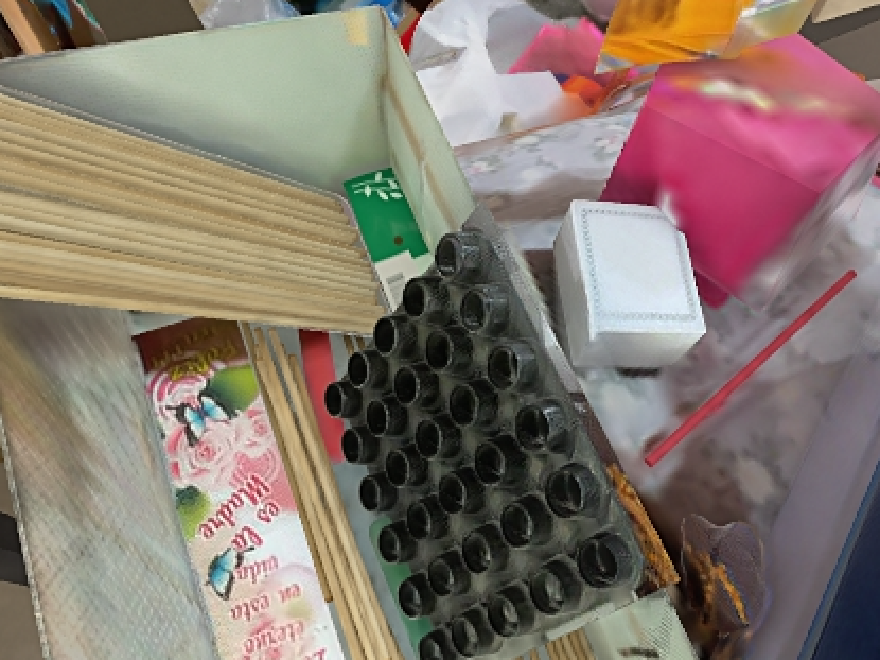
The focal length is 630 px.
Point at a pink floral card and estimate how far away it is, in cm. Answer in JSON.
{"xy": [261, 557], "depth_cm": 25.2}
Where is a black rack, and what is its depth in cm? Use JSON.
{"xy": [507, 482], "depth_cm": 20.2}
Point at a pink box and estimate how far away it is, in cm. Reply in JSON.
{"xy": [745, 130], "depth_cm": 22.0}
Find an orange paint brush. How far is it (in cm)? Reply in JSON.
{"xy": [707, 11], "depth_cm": 20.6}
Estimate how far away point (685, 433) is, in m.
0.24
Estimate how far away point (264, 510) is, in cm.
25.9
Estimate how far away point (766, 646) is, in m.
0.19
